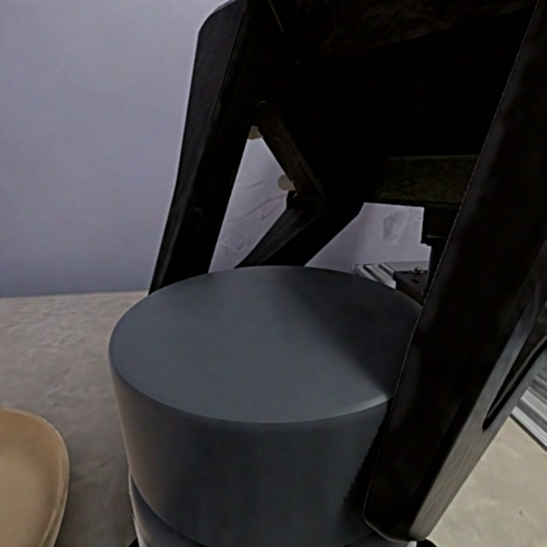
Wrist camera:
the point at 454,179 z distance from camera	86 millimeters
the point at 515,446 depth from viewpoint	223 millimeters
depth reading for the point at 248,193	555 millimeters
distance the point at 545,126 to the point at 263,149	541 millimeters
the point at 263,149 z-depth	535 millimeters
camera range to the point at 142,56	478 millimeters
